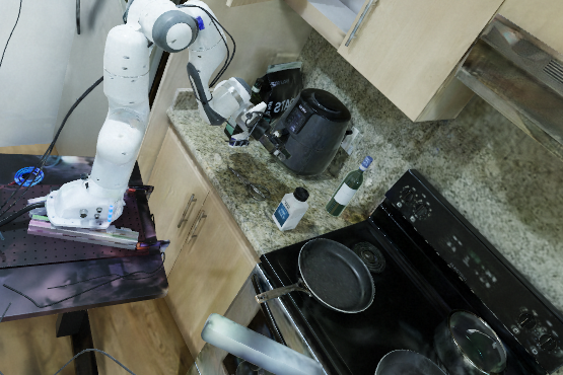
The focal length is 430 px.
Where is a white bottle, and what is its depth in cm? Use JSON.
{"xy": [282, 214], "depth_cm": 158.3}
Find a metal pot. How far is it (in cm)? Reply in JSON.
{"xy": [441, 343], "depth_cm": 137.0}
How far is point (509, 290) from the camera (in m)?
1.417
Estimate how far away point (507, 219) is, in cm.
148.8
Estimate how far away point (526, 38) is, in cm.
113.8
